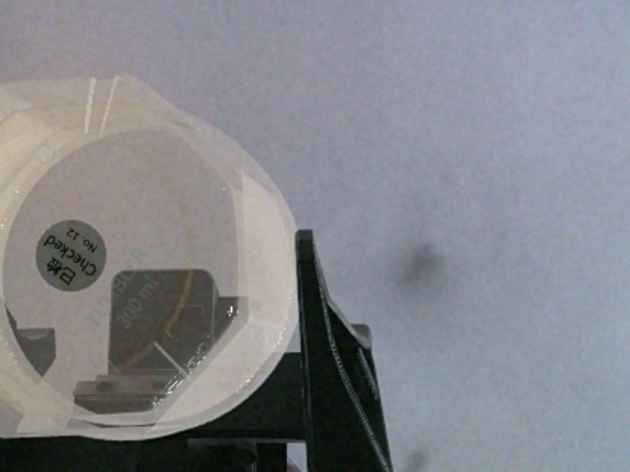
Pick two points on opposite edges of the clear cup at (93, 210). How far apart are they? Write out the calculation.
Physical size ≈ 6.3 cm
Edges: (91, 77), (98, 438)
Apparent size = √((98 - 91)² + (438 - 77)²) = 361 px
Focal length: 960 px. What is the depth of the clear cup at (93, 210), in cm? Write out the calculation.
Depth = focal length · physical size / apparent size = 960 · 6.3 / 361 = 16.8 cm
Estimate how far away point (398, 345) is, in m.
0.845
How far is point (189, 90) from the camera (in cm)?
86.0
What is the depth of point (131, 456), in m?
0.283
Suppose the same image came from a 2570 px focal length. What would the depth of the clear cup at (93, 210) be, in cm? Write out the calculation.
Depth = focal length · physical size / apparent size = 2570 · 6.3 / 361 = 44.9 cm
